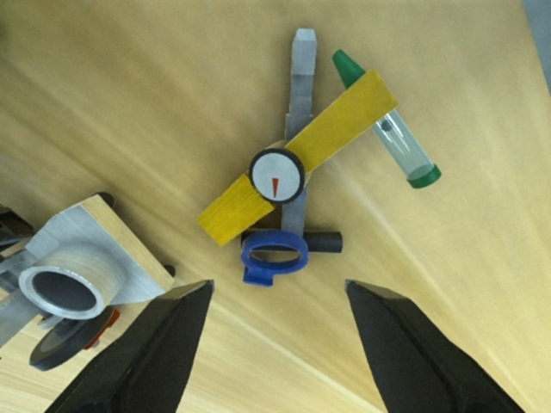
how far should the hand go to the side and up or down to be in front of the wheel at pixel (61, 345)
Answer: Left by 134 millimeters and down by 61 millimeters.
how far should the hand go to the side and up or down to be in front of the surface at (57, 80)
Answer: Left by 104 millimeters and up by 87 millimeters.
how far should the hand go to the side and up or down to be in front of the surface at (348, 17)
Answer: Right by 28 millimeters and up by 108 millimeters.
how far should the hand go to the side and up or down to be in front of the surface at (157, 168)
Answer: Left by 67 millimeters and up by 46 millimeters.
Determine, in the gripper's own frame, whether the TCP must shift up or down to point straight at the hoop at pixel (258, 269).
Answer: Down.
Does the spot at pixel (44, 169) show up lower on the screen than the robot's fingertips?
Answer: No.
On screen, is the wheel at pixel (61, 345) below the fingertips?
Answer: Yes.
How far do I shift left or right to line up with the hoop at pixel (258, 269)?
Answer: Left by 12 millimeters.
